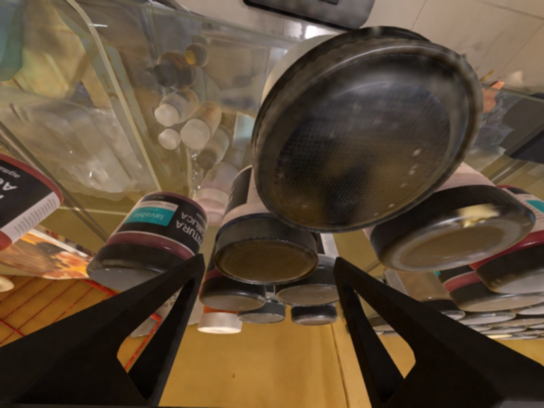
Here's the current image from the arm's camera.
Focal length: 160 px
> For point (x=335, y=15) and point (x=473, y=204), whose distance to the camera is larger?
Point (x=335, y=15) is the more distant one.
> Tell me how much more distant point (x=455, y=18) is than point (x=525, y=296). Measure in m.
0.577 meters more distance.
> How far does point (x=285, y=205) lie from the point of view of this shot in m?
Looks like 0.066 meters.
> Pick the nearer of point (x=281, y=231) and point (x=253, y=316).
Going with point (x=281, y=231).
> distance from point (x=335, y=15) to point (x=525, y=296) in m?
About 0.885 meters apart.
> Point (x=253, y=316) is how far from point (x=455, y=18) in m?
That's roughly 1.373 meters.
